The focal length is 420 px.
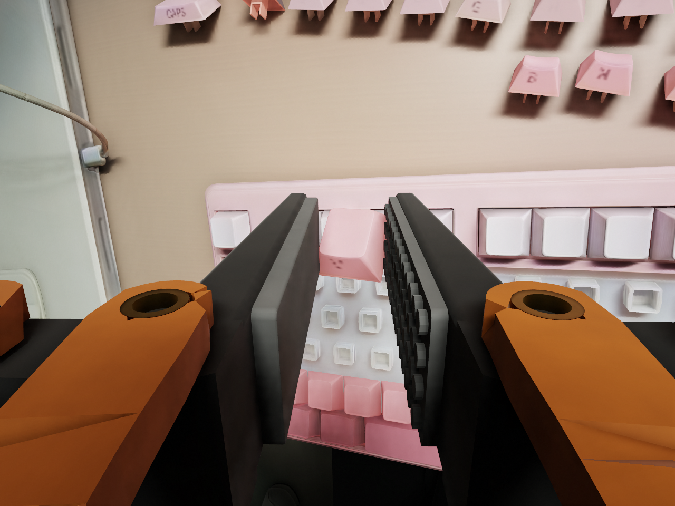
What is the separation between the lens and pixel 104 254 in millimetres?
272

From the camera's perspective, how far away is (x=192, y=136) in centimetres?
24.0

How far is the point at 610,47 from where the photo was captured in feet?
0.536

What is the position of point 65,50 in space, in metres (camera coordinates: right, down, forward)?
(-0.165, -0.122, 0.254)

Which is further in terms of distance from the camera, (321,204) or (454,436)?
(321,204)

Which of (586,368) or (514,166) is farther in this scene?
(514,166)

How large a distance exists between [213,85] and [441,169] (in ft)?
0.434

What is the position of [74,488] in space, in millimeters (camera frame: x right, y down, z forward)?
(-13, 11, 20)

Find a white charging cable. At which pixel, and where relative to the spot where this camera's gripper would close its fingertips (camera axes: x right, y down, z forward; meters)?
(94,155), offset (-0.151, -0.055, 0.147)

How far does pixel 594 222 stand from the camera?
0.148 m

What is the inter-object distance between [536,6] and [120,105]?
0.750 ft

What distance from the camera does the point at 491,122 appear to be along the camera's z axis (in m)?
0.183

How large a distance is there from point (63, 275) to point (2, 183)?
0.076 m

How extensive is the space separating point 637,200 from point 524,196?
0.035 metres

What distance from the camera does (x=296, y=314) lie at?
66 mm

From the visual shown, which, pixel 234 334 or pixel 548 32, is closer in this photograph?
pixel 234 334

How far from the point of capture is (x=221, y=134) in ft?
0.765

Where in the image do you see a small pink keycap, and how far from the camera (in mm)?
(355, 402), 197 mm

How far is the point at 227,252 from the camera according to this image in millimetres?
210
